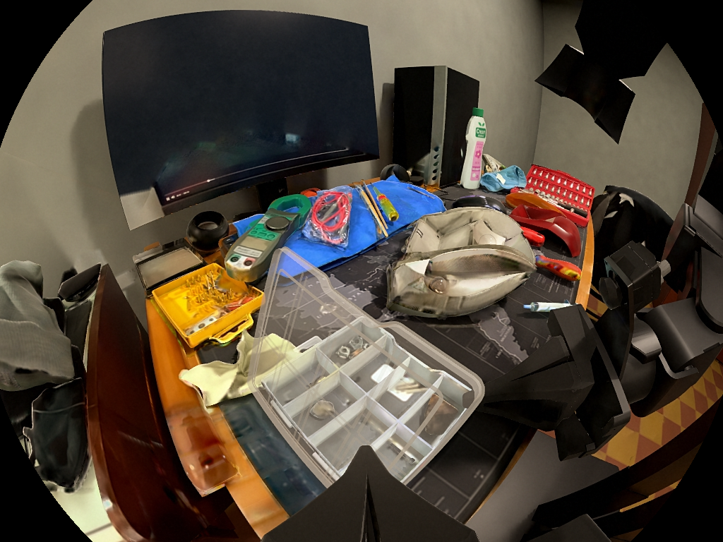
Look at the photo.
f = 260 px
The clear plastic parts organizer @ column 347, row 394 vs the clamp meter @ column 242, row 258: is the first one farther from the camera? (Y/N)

N

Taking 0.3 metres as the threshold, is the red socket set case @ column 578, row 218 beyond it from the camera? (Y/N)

Y

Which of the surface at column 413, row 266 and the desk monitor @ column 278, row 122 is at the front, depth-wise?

the surface at column 413, row 266

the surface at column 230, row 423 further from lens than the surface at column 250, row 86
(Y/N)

N

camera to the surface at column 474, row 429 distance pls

about 0.168 metres

